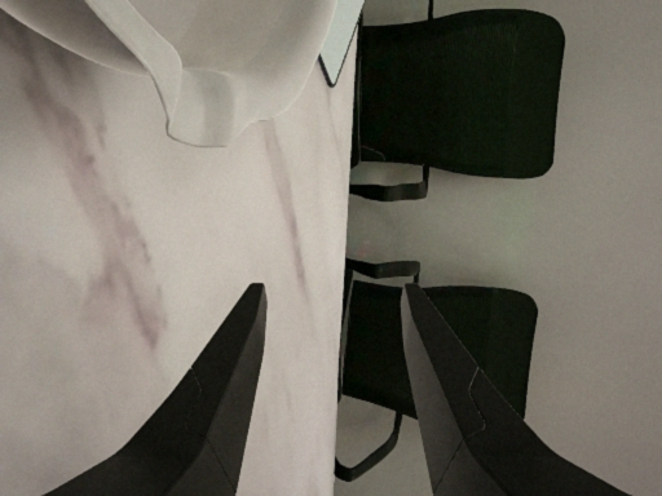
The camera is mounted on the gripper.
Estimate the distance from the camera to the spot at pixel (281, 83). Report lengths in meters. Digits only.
0.209

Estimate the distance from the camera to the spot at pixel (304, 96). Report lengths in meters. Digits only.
0.509

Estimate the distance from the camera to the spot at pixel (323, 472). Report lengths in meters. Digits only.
0.712

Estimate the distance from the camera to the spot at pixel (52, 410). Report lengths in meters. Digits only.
0.257

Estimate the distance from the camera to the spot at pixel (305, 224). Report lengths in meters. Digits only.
0.549

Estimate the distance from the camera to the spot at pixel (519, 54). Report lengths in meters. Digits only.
1.212

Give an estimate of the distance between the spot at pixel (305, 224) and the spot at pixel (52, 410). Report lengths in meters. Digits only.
0.348

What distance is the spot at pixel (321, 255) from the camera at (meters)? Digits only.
0.606

